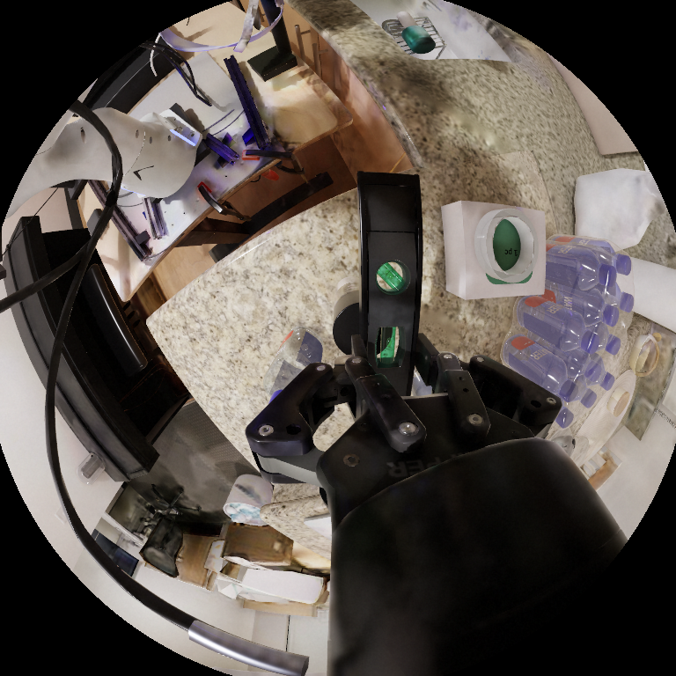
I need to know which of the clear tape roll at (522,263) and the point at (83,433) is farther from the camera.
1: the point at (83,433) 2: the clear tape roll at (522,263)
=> 1
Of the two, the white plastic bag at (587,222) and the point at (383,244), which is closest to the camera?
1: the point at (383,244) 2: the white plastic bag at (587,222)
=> 1
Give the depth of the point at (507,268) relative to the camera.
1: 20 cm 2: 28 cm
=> 2
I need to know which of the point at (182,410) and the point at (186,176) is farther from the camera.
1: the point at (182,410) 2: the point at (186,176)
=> 1
